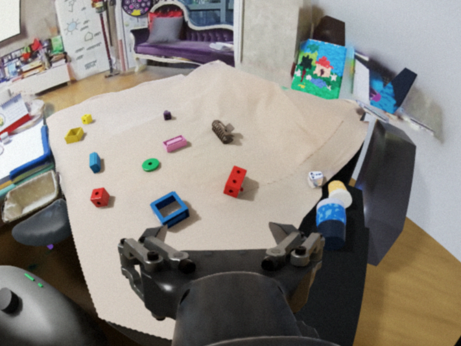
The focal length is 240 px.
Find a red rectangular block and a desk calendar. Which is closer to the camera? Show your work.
Red rectangular block: pixel (234, 187), depth ≈ 54.3 cm
Desk calendar: pixel (17, 117), depth ≈ 107.2 cm
Comparison: 54.3 < 107.2
Closer to the camera: red rectangular block
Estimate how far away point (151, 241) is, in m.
0.141
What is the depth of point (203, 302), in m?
0.076
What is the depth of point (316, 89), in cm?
84.6
